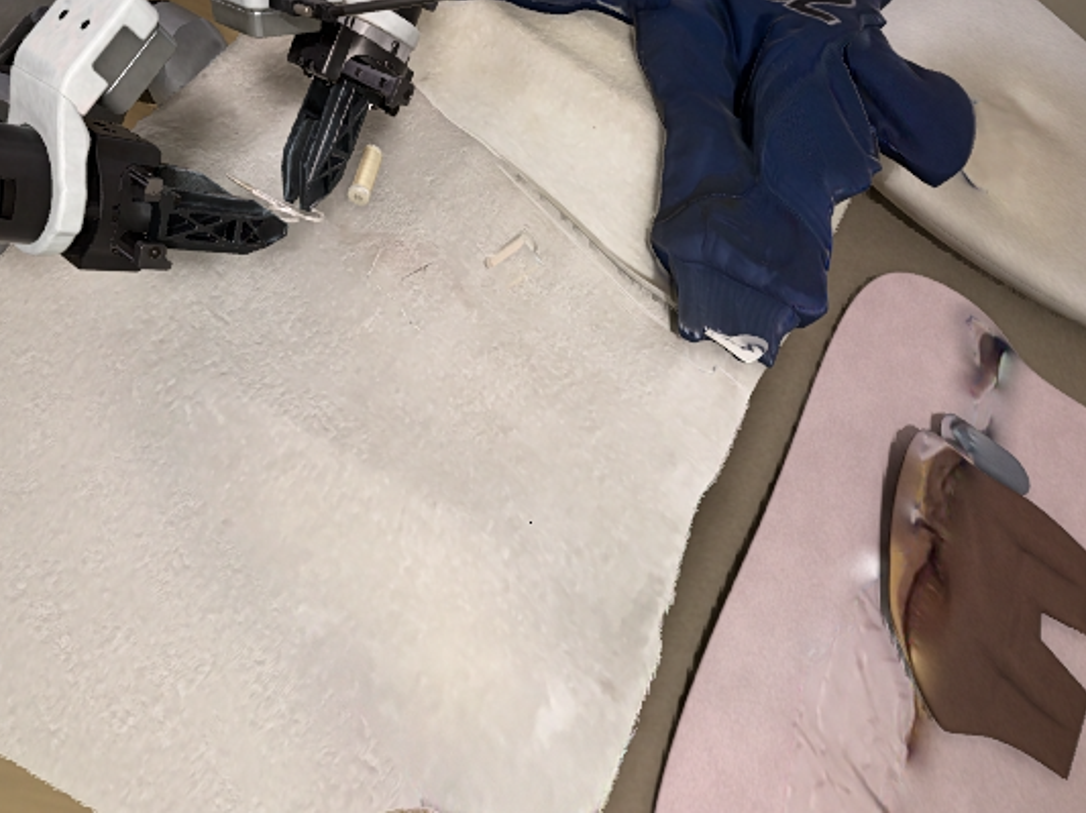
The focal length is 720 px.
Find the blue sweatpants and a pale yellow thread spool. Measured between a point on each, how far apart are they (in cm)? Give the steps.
Blue sweatpants: at (730, 102), depth ≈ 75.1 cm
Pale yellow thread spool: at (371, 159), depth ≈ 60.5 cm
Offset in the image plane ≈ 36.6 cm
Depth offset = 75.1 - 60.5 = 14.6 cm
Straight-line distance = √(offset in the image plane² + depth offset²) = √(36.6² + 14.6²) = 39.4 cm
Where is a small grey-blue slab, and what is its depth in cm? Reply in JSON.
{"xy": [981, 445], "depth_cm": 96.8}
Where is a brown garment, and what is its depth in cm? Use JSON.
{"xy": [944, 540], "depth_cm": 89.5}
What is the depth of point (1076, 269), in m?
1.11
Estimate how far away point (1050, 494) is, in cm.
100.9
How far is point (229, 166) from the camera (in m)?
0.57
